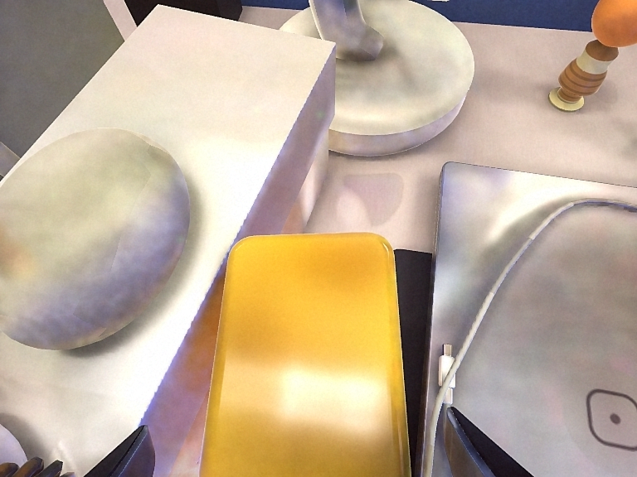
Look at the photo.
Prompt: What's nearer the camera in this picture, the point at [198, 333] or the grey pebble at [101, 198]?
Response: The grey pebble at [101, 198] sits closer.

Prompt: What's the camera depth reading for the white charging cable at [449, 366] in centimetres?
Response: 21.1cm from the camera.

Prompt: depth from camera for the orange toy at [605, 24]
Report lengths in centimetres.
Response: Roughly 26.3cm.

